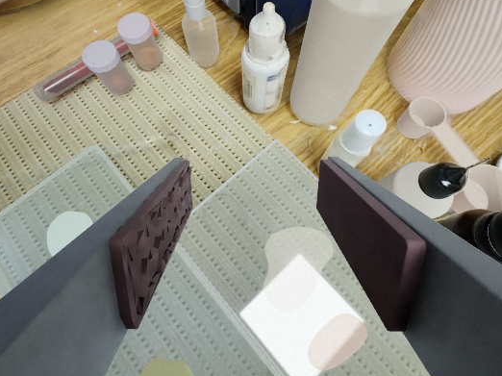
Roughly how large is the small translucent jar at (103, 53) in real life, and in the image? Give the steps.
Actual size ~ 2.3 cm
Endpoints: (89, 68), (113, 44)
Apparent size = sqrt((113 - 89)**2 + (68 - 44)**2) = 34 px
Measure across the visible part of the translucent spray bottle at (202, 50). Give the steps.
Actual size ~ 3.8 cm
Endpoints: (198, 20), (205, 67)
Apparent size = sqrt((205 - 198)**2 + (67 - 20)**2) = 48 px
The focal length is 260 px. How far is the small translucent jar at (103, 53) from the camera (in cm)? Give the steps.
Depth = focal length * actual size / apparent size = 260 * 2.3 / 34 = 17.6 cm
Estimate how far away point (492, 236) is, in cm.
10.5
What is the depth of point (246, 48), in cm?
15.8
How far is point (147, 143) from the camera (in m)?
0.194
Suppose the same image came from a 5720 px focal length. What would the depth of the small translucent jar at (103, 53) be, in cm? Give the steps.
Depth = focal length * actual size / apparent size = 5720 * 2.3 / 34 = 386.9 cm
